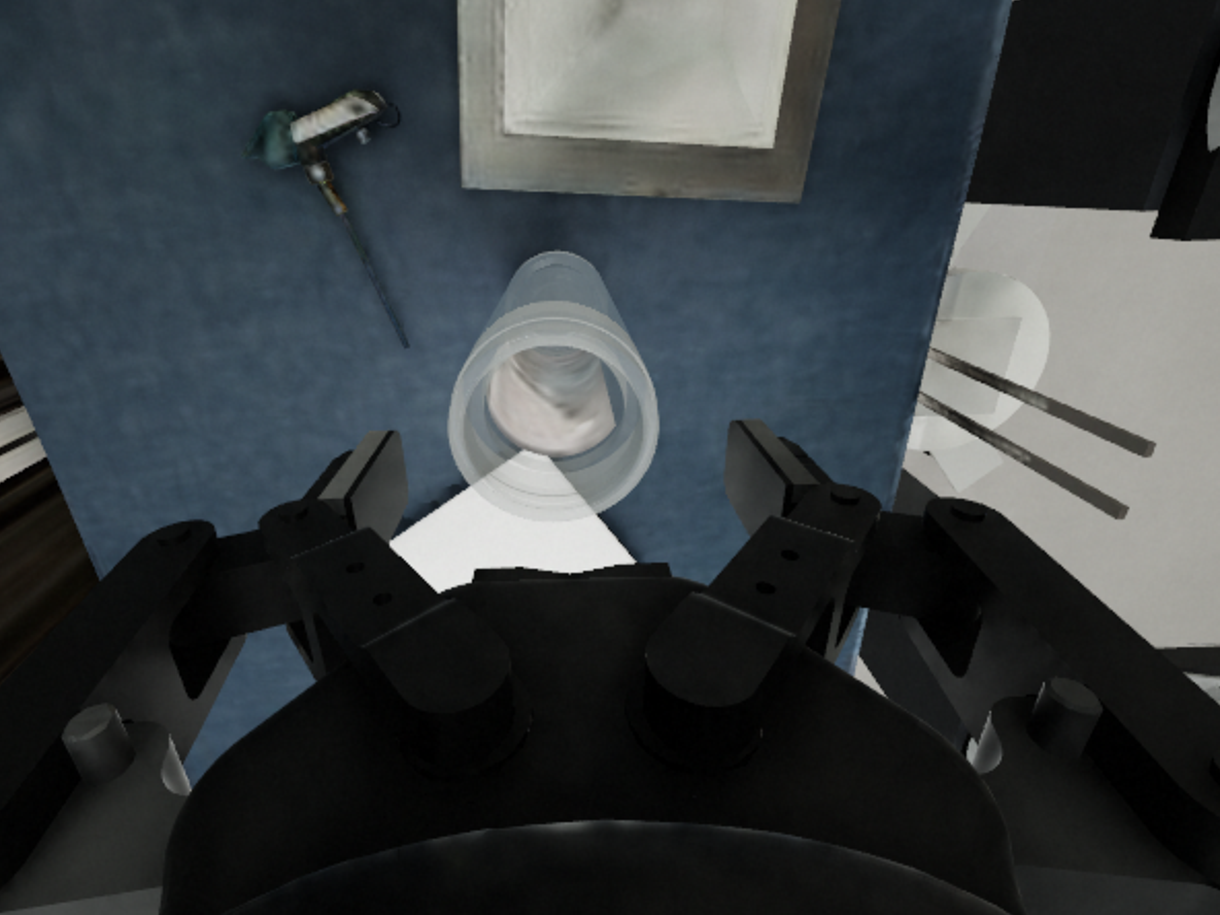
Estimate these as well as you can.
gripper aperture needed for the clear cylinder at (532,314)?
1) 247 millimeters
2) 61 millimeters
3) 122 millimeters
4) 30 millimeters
2)
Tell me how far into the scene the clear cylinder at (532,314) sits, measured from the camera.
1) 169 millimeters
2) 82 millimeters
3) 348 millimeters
1)
